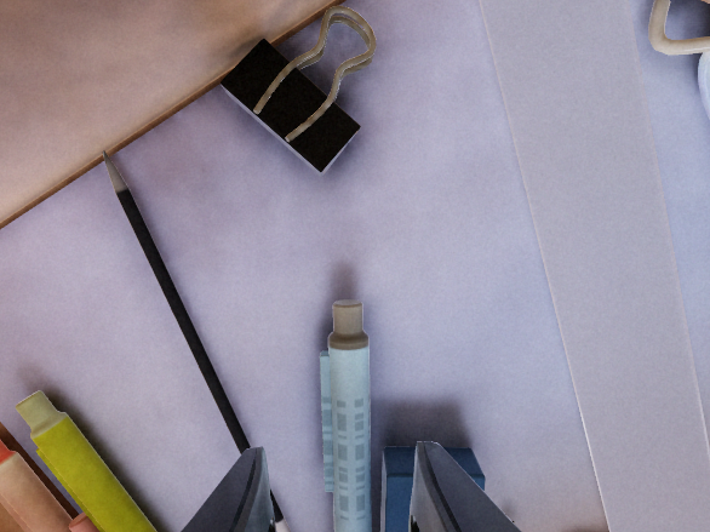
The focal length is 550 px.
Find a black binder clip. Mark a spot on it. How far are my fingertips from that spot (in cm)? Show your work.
Where the fingertips would meet: pixel (337, 476), depth ≈ 9.9 cm
Black binder clip: pixel (256, 85), depth ≈ 11.0 cm
Ahead = object depth - fingertip depth = 11.0 - 9.9 = 1.1 cm
Right of the fingertips ≈ -1.6 cm
Down from the fingertips ≈ -7.5 cm
Total distance = √(ahead² + right² + down²) = √(1.1² + (-1.6)² + (-7.5)²) = 7.7 cm
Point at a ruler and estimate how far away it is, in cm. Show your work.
Pixel: (577, 69)
Edge pixels: (541, 255), (671, 232)
Apparent size = √((671 - 541)² + (255 - 232)²) = 132 px
Real size ≈ 2.9 cm
Distance = focal length × real size / apparent size = 550 × 2.9 / 132 = 12.1 cm
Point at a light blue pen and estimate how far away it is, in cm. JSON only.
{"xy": [354, 476], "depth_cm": 13.3}
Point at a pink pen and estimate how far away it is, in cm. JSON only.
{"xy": [17, 487], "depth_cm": 13.9}
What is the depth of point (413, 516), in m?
0.091
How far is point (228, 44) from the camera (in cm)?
10.4
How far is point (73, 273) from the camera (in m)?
0.131
